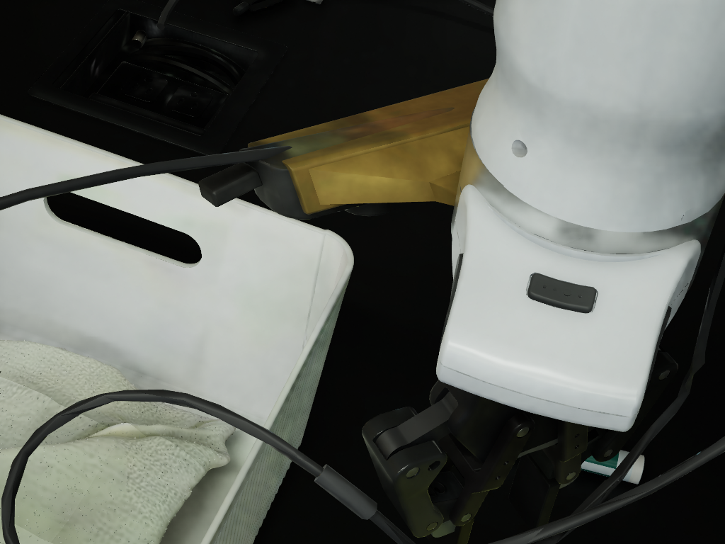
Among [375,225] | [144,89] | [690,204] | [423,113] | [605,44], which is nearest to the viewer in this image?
[605,44]

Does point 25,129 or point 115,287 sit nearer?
point 25,129

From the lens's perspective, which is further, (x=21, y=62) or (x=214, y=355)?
(x=21, y=62)

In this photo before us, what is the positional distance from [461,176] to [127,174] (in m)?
0.113

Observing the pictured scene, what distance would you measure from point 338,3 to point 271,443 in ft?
2.663

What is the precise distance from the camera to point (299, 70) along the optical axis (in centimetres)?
112.2

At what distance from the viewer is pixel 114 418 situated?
78.4 cm

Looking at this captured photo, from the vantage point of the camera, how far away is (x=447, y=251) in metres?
0.989

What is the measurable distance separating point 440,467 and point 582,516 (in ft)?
0.214

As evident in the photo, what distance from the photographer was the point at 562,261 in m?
0.429

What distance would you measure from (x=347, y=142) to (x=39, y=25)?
0.688 m

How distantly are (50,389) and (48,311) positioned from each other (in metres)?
0.088

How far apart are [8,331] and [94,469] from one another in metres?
0.189

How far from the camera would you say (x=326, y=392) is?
880 millimetres

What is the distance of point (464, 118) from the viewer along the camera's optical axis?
522mm

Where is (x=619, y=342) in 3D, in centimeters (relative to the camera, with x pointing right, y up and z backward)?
(7.9, -2.2, -41.5)

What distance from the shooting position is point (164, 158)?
1024 mm

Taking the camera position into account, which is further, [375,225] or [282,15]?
[282,15]

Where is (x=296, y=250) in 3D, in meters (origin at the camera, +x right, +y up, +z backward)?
(-0.037, 0.012, -0.760)

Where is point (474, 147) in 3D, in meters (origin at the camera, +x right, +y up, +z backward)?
(0.037, 0.041, -0.443)

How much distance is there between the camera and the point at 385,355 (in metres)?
0.909

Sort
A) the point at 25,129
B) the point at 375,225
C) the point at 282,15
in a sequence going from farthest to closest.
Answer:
the point at 282,15, the point at 375,225, the point at 25,129

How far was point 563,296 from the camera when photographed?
420mm
